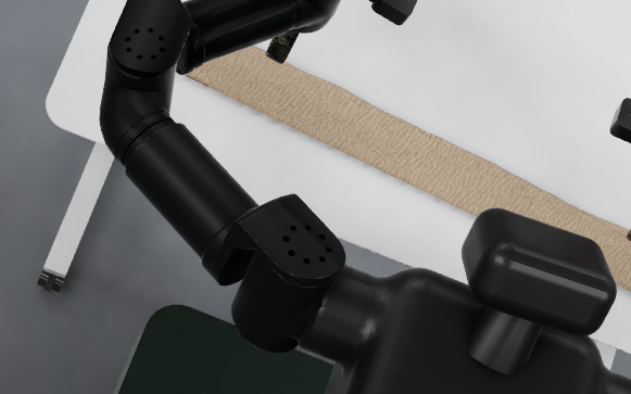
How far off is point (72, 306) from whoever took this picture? Roughly 3.02 m
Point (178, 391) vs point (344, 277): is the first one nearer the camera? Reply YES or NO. NO
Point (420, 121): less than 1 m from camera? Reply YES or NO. NO
